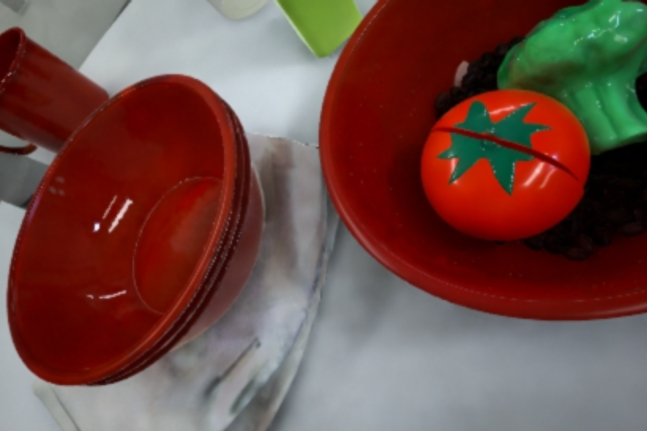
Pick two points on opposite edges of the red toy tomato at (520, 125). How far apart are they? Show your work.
True size ≈ 4.8 cm
Edges: (459, 104), (590, 150)
Size in pixels = √((590 − 459)² + (150 − 104)²) = 139 px
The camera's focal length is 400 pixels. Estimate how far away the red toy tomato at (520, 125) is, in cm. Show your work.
Distance = focal length × true size ÷ size in pixels = 400 × 4.8 ÷ 139 = 13.8 cm
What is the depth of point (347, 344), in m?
0.193
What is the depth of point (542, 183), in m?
0.131
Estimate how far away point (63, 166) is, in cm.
24.8
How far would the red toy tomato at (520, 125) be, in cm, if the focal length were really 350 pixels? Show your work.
Distance = focal length × true size ÷ size in pixels = 350 × 4.8 ÷ 139 = 12.1 cm
